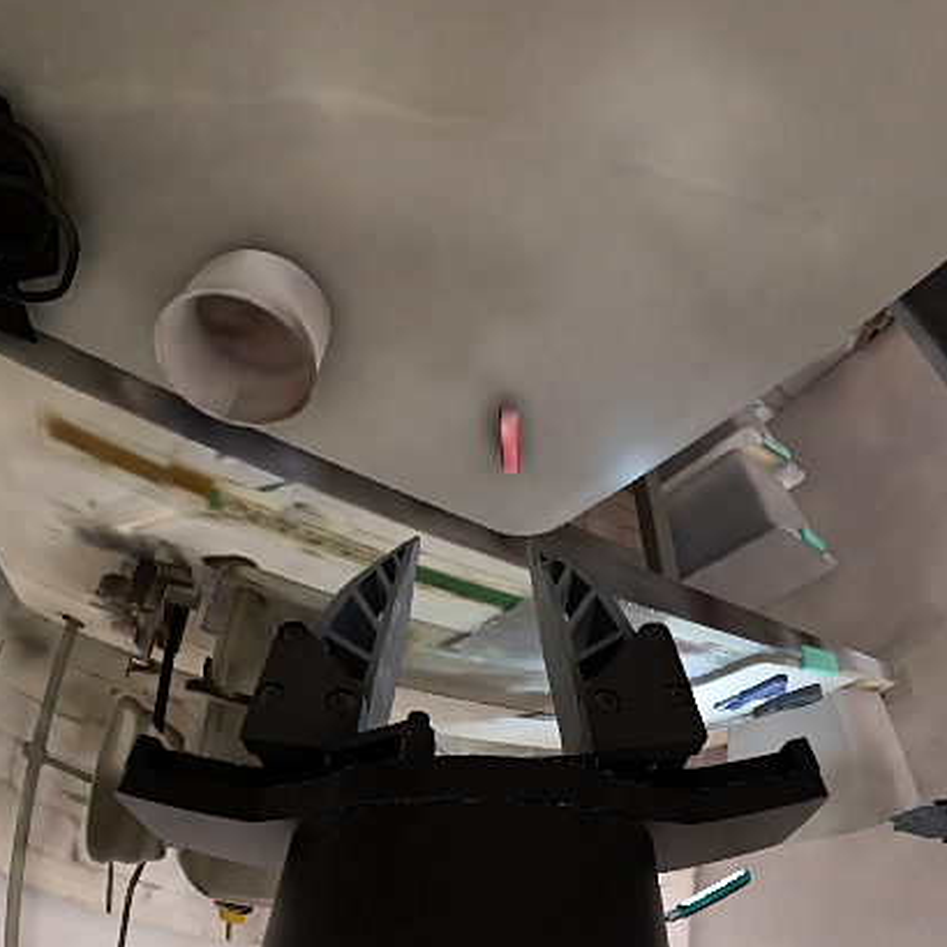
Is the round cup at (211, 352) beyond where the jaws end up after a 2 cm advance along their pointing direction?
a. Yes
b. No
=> a
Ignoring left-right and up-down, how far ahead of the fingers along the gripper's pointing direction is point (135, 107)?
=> 1.7 cm
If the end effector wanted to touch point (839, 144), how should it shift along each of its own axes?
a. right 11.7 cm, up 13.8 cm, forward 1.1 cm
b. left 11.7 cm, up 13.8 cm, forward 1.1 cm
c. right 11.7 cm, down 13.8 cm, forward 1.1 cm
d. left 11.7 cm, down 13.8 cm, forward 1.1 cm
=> a
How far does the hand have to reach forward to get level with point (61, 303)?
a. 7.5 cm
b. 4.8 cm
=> b
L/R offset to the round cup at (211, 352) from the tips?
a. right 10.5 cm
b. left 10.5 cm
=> b
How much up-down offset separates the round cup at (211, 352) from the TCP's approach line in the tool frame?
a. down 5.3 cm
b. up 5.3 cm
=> b
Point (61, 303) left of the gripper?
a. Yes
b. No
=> a
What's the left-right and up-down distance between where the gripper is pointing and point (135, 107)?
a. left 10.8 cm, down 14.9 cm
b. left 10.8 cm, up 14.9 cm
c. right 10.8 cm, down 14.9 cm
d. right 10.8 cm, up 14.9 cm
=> b
